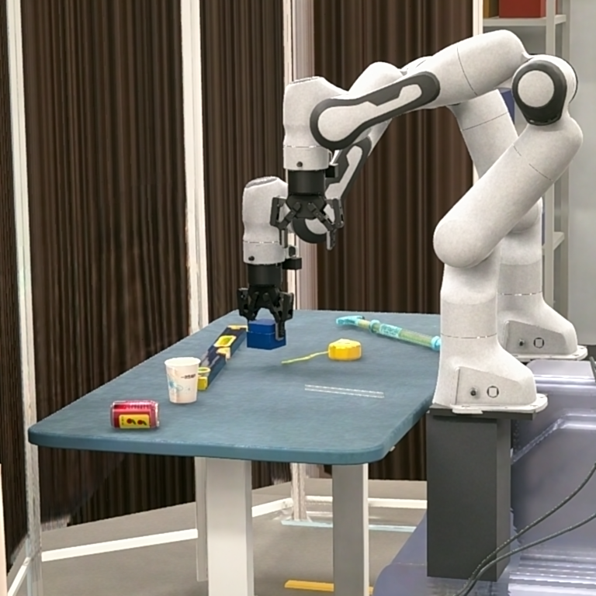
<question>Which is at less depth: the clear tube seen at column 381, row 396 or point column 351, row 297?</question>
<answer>clear tube seen at column 381, row 396</answer>
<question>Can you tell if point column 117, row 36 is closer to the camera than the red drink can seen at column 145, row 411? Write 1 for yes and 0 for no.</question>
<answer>0</answer>
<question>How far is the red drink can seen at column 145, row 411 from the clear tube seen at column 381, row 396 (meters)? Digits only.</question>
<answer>0.52</answer>
